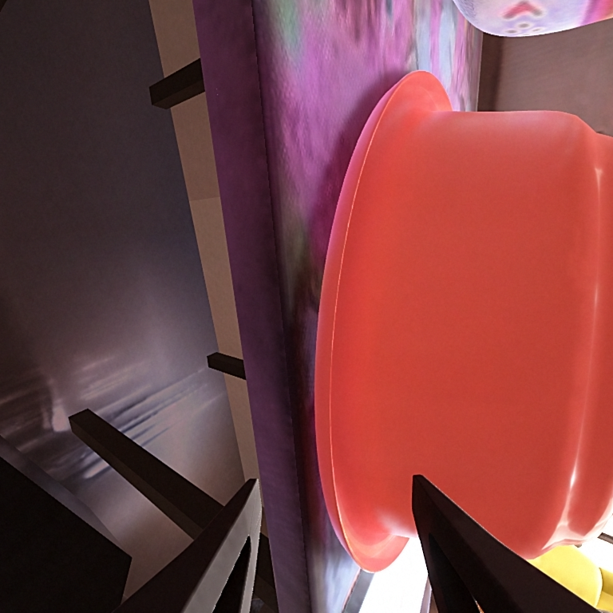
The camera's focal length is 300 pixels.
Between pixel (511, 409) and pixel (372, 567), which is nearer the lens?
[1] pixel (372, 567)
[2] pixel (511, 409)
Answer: 2
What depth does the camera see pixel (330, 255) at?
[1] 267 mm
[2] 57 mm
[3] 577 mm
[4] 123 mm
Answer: 4
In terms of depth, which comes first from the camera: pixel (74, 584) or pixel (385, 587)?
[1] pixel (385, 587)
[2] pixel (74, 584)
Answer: 1
